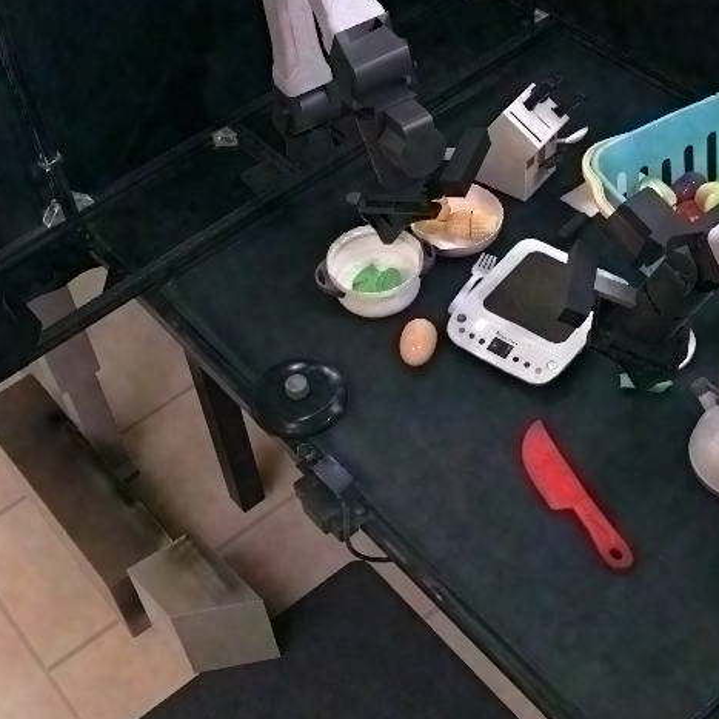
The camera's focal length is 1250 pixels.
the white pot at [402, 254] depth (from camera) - 5.2 ft
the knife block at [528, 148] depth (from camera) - 5.1 ft
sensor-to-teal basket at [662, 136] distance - 5.0 ft
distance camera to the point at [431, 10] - 6.3 ft
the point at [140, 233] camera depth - 5.5 ft
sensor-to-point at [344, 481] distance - 4.4 ft
